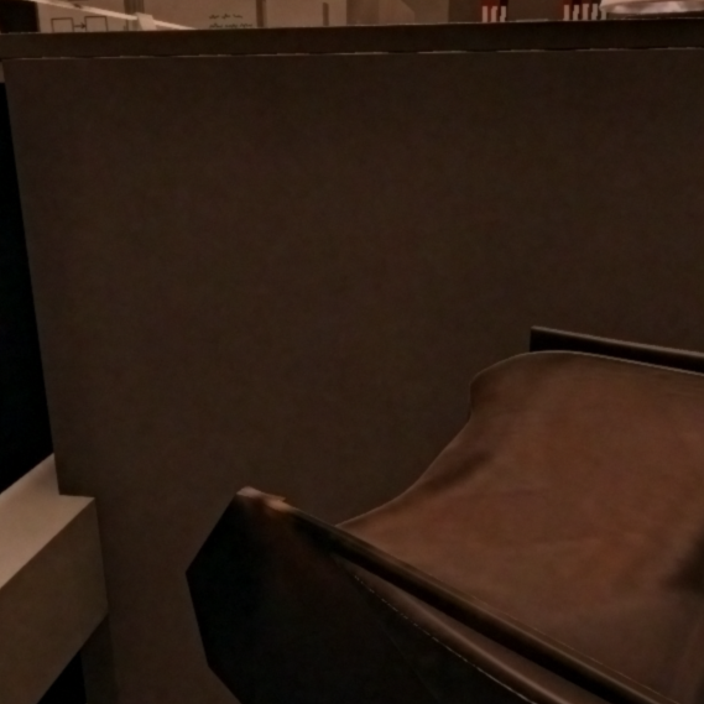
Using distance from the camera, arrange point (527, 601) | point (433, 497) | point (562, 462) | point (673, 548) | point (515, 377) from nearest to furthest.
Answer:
point (527, 601) < point (673, 548) < point (433, 497) < point (562, 462) < point (515, 377)

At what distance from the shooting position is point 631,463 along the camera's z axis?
277 mm

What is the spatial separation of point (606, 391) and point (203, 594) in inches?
7.30

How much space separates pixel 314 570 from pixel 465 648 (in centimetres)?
5.9

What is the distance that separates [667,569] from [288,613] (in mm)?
107

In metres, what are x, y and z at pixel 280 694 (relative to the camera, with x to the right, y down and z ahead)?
(-0.023, 0.108, 0.255)

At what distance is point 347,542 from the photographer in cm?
21.5

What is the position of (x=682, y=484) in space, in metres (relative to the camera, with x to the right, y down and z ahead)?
(0.105, 0.042, 0.263)

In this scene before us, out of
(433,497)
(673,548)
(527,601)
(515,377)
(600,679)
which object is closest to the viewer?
(600,679)

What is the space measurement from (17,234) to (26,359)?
114mm

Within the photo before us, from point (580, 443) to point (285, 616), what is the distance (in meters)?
0.12

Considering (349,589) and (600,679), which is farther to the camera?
(349,589)

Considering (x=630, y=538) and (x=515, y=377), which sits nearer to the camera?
(x=630, y=538)

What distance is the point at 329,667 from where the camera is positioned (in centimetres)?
23.3

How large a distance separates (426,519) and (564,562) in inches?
1.63

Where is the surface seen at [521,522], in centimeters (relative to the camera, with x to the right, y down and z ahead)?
(4.9, 4.9, 23.7)

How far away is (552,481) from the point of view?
0.863 feet

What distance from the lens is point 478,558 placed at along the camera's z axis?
0.712 ft

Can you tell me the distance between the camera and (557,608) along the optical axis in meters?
0.20

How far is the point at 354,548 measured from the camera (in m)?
0.21

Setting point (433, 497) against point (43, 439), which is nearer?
point (433, 497)

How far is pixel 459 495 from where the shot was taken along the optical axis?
0.829 ft

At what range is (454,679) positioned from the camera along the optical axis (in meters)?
0.19
